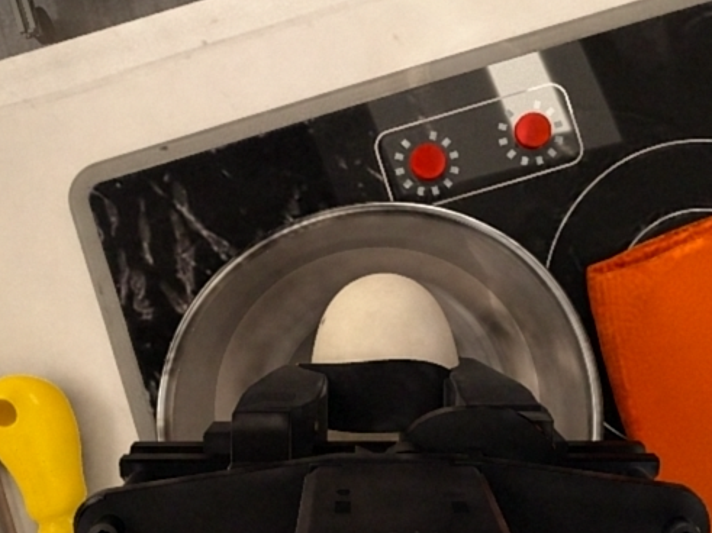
How far away does the toy knife at <21, 417> sit from the point where this was shot? Round it. Reply in plain English.
Answer: The camera is 9 in from the toy knife at <21, 417>.
Calculate the distance from the point at <373, 68> to the toy knife at <21, 417>. Round it. Reply in plain English.
Answer: It comes to 6 in.
From where the camera stands, is the point at <601, 432> or the point at <588, 35> closer? Reply in plain English.
Answer: The point at <601, 432>, I think.
whats closer to the camera the point at <367, 409> or the point at <456, 275>
Reply in plain English.
Answer: The point at <367, 409> is nearer.
Find the depth of the point at <373, 68>. Round it. Reply in plain English.
Answer: Roughly 10 in.
How far into the scene is the point at <312, 18>, counting from the camera? Round it. Reply in plain English.
Answer: Somewhere near 10 in.
How far is the point at <367, 409> away from the point at <601, 432>? Round it. Reply in plain English.
Answer: Somewhere around 3 in.
the camera and the point at <16, 241> less than 4 in apart? (Y/N)
Answer: N.
